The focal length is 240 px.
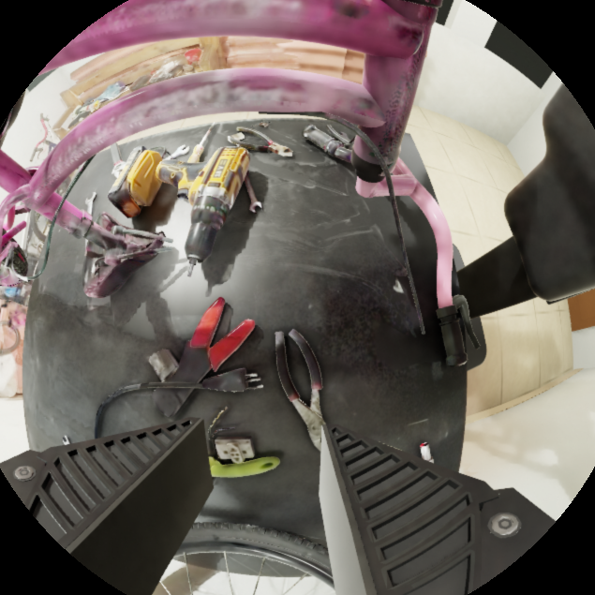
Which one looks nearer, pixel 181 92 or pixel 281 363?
pixel 181 92

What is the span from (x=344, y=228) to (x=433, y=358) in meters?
0.238

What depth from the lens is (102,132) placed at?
0.091 meters

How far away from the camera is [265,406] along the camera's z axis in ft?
0.908

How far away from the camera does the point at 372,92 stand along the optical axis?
0.353 feet

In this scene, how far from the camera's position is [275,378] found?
287 mm

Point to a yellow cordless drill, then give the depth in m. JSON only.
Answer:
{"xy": [211, 205], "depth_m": 0.283}

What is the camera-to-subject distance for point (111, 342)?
28.6 cm

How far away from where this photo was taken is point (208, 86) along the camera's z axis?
0.091 meters

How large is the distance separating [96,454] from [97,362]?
380 mm

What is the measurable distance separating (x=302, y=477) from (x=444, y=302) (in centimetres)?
31.3

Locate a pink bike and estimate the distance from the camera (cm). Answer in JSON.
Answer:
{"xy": [391, 102], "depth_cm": 10.9}

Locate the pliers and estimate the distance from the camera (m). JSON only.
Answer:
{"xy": [315, 423], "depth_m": 0.264}

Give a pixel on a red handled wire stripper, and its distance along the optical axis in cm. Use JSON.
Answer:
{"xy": [200, 357], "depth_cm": 27.4}

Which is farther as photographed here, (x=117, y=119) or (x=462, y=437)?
(x=462, y=437)

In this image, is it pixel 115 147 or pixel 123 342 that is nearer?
pixel 123 342

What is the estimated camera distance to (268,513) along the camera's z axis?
0.232 meters

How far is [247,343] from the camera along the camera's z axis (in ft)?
0.974

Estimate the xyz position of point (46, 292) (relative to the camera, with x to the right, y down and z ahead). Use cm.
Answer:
(-53.9, -1.0, 29.9)

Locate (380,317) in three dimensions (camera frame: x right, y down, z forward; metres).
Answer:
(0.115, 0.027, 0.312)

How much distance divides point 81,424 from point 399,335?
55.0 cm
